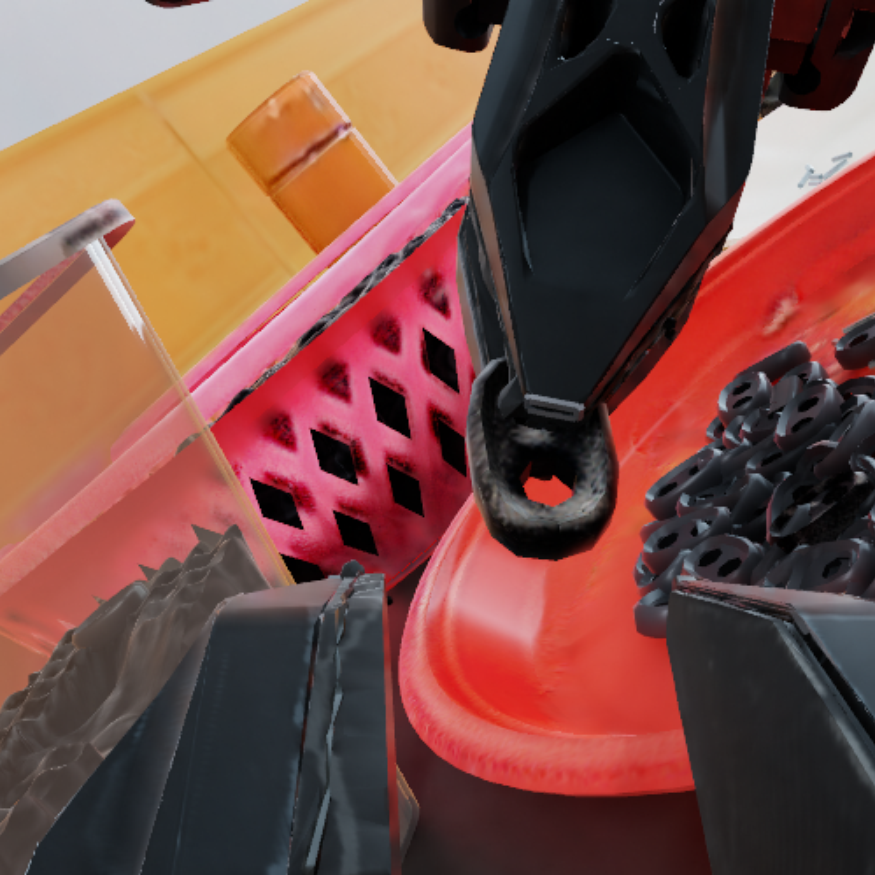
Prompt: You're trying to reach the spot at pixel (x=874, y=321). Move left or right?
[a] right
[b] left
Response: [a] right

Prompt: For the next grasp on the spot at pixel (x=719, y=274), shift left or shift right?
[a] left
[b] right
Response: [b] right

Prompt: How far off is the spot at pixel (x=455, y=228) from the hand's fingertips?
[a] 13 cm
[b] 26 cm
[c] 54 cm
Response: [b] 26 cm

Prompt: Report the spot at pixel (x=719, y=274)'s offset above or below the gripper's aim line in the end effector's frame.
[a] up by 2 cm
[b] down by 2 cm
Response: [b] down by 2 cm

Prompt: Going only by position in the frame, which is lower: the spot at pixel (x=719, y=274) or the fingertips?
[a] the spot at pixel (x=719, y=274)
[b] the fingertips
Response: [b] the fingertips

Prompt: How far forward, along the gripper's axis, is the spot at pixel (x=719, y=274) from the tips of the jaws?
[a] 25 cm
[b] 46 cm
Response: [a] 25 cm

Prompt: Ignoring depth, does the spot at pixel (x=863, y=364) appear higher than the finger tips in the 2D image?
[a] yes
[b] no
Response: [a] yes

